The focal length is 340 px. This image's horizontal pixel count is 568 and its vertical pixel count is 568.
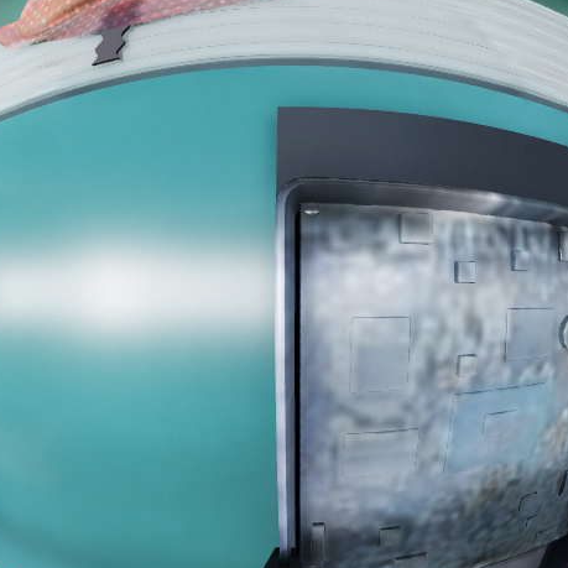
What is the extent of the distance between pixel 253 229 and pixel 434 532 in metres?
0.13

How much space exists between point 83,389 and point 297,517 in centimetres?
11.6

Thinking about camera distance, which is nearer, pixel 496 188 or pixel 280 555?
pixel 280 555

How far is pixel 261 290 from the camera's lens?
0.453 feet

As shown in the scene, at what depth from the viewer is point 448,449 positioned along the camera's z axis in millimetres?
85

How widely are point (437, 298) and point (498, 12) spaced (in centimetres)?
18.4

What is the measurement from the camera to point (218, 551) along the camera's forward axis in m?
0.14

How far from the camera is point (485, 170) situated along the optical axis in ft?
0.42

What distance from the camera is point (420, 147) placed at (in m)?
0.13

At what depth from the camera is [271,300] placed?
13.8cm

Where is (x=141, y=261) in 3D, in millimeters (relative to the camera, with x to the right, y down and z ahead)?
(-62, -10, 140)

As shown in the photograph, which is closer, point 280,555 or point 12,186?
point 280,555

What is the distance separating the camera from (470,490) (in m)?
0.09

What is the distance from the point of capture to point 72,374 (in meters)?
0.14

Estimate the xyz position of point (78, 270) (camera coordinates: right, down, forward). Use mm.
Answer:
(-96, -7, 142)

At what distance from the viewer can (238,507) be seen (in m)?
0.14

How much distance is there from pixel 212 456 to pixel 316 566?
0.230 feet

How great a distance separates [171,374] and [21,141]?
156 millimetres

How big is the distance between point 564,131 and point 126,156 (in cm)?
22.5

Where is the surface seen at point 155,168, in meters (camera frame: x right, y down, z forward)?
(-0.057, -0.051, 0.140)

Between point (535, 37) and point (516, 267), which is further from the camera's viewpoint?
point (535, 37)
